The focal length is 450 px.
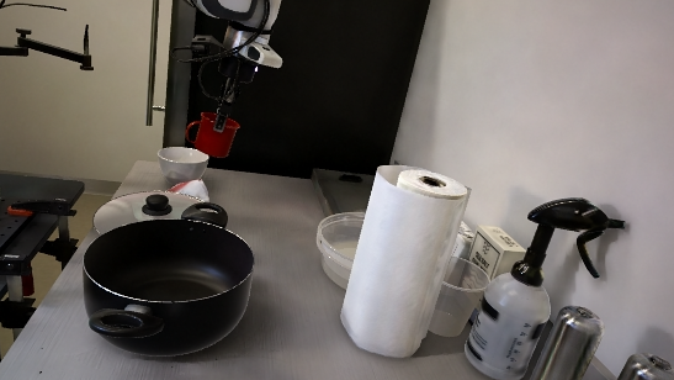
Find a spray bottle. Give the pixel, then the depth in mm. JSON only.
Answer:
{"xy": [502, 315], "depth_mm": 679}

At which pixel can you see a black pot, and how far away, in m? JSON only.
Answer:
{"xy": [144, 279], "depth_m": 0.774}

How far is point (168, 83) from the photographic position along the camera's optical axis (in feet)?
4.327

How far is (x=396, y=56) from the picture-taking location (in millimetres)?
1405

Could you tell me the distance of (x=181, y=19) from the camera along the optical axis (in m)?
1.254

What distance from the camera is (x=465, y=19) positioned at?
3.745 ft

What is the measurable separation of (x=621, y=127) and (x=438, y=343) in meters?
0.444

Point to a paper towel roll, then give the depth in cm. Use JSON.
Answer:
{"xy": [423, 239], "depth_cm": 63.9}

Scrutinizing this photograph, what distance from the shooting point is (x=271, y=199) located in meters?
1.222

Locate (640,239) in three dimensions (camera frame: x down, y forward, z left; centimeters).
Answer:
(6.7, 60.3, -40.8)

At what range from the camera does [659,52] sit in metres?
0.605

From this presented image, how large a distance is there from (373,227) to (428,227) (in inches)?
3.34

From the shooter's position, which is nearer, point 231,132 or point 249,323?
point 249,323

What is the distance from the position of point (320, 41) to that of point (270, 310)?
874 mm

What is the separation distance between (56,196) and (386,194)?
69.4 centimetres

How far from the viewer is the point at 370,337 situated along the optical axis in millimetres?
707

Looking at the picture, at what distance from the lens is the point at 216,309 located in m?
0.615

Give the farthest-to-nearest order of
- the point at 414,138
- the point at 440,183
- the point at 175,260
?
1. the point at 414,138
2. the point at 175,260
3. the point at 440,183

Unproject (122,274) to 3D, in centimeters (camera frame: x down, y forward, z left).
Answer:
(14.3, 75.4, 36.3)

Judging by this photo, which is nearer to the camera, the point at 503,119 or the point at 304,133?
the point at 503,119

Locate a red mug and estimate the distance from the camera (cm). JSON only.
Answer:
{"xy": [213, 141], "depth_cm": 101.6}
